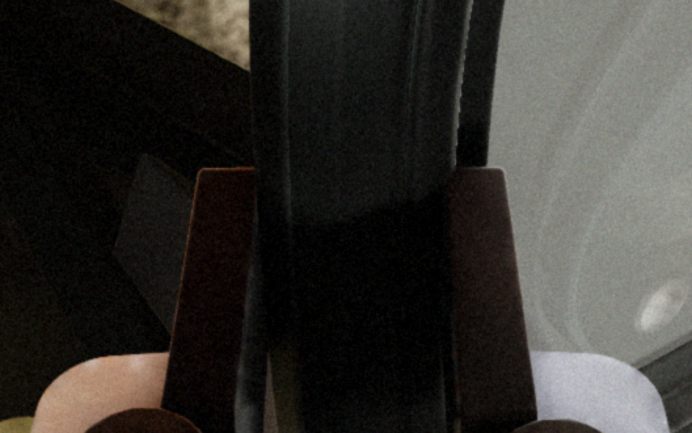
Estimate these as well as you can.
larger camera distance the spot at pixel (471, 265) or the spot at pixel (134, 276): the spot at pixel (134, 276)
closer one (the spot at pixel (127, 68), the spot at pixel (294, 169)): the spot at pixel (294, 169)
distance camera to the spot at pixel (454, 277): 12.2 cm
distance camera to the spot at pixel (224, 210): 12.9 cm
